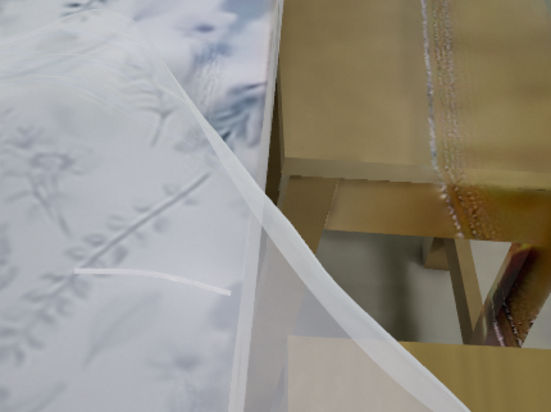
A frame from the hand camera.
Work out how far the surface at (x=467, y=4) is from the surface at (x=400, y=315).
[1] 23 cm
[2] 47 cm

[2] 47 cm

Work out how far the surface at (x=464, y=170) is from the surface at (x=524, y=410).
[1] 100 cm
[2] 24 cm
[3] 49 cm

[2] 24 cm

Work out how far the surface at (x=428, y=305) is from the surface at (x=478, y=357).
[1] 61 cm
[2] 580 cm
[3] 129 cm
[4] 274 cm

[1] 61 cm

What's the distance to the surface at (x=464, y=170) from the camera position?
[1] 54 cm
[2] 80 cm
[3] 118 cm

[2] 80 cm

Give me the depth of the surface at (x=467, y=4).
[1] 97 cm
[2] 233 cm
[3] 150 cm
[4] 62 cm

[1] 97 cm

